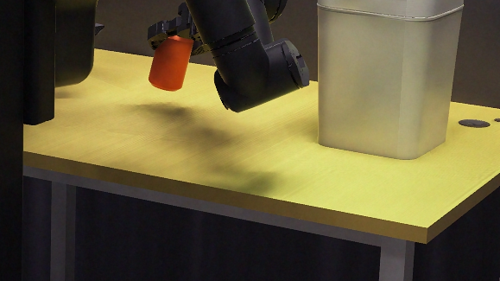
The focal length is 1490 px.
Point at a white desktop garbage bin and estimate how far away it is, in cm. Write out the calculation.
Position in the image: (364, 30)
Edges: (317, 56), (454, 69)
Apparent span = sqrt((454 - 317)**2 + (69 - 56)**2) = 138 px
True span ~ 24.9 cm
Depth = focal length * true span / apparent span = 1490 * 24.9 / 138 = 268.8 cm
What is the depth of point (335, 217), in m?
2.26
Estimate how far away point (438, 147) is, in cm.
264.2
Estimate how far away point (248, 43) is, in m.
2.20
